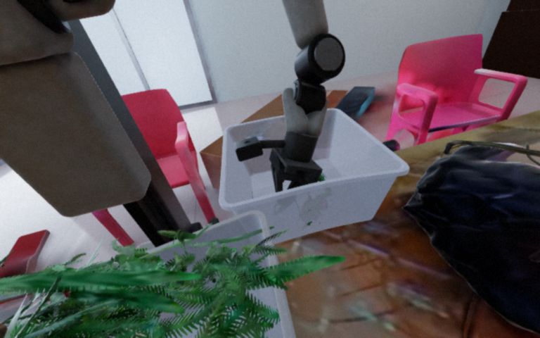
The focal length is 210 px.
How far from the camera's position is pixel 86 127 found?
0.341 m

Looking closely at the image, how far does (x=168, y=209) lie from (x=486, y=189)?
0.723m

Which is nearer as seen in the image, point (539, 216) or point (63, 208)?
point (539, 216)

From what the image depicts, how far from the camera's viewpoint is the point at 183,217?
743 millimetres

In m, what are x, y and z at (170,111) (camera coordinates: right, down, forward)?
(-0.563, -0.324, 1.167)

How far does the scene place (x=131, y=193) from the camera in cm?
42.6

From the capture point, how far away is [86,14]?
294 mm

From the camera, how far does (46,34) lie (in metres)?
0.269

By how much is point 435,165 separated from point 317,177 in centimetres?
26.8

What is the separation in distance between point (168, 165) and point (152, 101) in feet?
1.210

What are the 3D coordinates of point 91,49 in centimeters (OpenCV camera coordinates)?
(-38.4, -25.6, 44.3)

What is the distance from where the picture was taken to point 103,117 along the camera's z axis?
1.209ft

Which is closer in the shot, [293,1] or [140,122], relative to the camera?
[293,1]

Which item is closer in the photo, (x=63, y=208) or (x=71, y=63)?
(x=71, y=63)

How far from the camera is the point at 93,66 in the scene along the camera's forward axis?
437mm

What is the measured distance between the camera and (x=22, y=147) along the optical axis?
334 millimetres

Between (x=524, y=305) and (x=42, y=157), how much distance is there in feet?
2.330
